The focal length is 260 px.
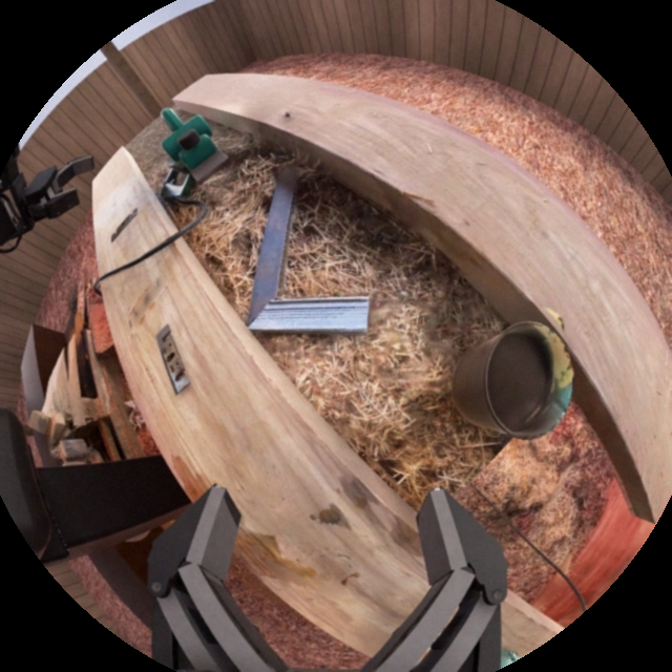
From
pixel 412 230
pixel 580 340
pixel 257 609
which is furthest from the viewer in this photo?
pixel 257 609

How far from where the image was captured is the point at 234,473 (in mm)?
211

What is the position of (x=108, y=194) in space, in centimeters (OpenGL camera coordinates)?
(-61.4, 38.1, -42.0)

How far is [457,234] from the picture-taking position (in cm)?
22.4

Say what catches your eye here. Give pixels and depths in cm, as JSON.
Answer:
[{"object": "grey slotted plate", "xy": [174, 364], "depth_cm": 24.2}, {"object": "green electric planer", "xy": [188, 145], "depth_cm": 35.5}, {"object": "pale plank", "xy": [506, 246], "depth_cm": 20.7}, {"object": "steel try square", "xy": [312, 309], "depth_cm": 28.8}]

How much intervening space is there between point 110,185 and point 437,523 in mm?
921

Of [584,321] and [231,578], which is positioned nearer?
[584,321]

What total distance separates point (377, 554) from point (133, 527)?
473 mm

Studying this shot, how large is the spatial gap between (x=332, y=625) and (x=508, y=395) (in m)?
0.308

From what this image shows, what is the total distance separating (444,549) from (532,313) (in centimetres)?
23.0

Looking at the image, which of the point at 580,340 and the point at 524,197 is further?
the point at 524,197

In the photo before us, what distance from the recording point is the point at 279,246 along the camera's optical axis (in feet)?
1.074

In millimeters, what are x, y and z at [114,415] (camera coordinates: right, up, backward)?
(-1282, -460, -1045)

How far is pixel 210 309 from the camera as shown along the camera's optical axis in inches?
10.04

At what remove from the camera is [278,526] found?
192 millimetres

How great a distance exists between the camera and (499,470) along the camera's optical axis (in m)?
0.718

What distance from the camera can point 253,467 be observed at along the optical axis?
20.9 cm

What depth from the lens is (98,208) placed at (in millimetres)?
417
